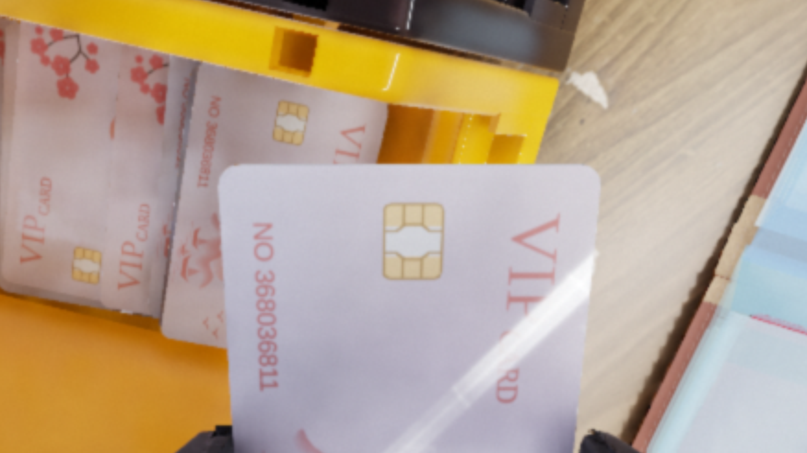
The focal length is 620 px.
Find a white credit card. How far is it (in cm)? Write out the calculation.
Location: (358, 278)
Opposite edges: (230, 385), (580, 385)
Size in pixels = 580 - 230 = 350 px
True size: about 5.4 cm
Depth = focal length * true size / size in pixels = 620 * 5.4 / 350 = 9.6 cm
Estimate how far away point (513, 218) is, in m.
0.088
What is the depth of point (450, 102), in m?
0.121
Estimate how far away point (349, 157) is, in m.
0.178
